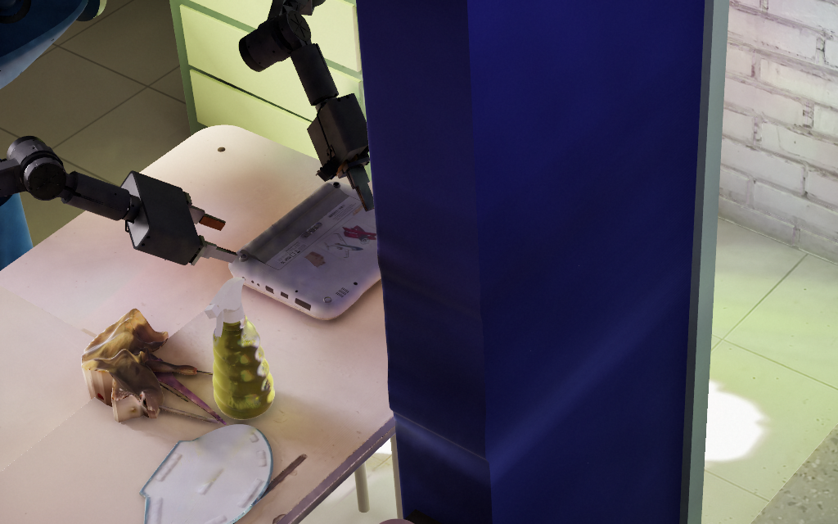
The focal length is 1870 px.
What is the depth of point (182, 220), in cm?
265.0
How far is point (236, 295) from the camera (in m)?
2.48
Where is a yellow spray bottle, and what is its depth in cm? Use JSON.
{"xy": [249, 391], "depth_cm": 253.9}
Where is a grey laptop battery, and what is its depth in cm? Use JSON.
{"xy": [255, 250], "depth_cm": 280.6}
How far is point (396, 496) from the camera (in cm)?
335.4
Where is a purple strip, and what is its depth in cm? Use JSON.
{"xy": [169, 381], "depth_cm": 264.2}
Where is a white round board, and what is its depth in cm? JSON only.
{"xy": [225, 494], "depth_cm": 245.8}
